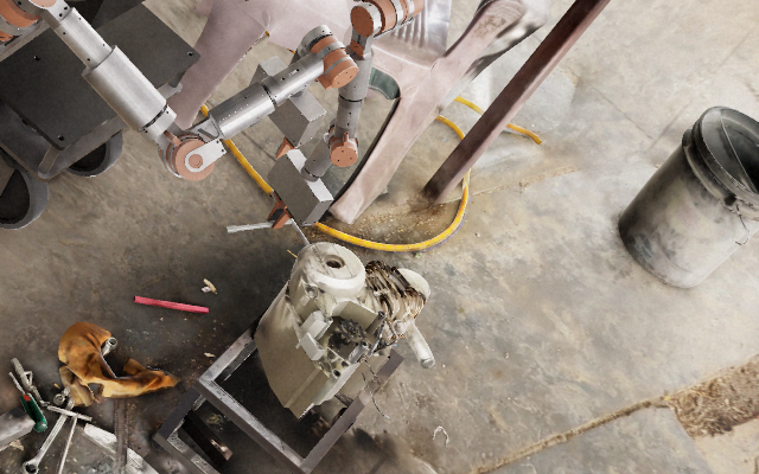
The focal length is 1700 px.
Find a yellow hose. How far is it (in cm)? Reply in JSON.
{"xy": [333, 231], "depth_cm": 386.0}
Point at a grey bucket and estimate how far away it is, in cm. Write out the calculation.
Position in the image: (715, 170)
Endpoints: (661, 164), (752, 235)
Apparent size = sqrt((752 - 661)**2 + (235 - 164)**2) = 115 px
Real size ~ 29.0 cm
Depth = focal length * real size / apparent size = 1700 * 29.0 / 115 = 428.7 cm
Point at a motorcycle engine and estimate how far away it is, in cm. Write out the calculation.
Position in the image: (330, 344)
Endpoints: (256, 331), (417, 329)
Apparent size = sqrt((417 - 256)**2 + (331 - 329)**2) = 161 px
Real size ~ 31.7 cm
Depth = focal length * real size / apparent size = 1700 * 31.7 / 161 = 334.7 cm
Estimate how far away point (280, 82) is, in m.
2.875
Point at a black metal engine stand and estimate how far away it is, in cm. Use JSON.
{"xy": [237, 414], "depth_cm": 305.2}
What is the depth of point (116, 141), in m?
3.478
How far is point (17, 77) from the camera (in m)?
3.117
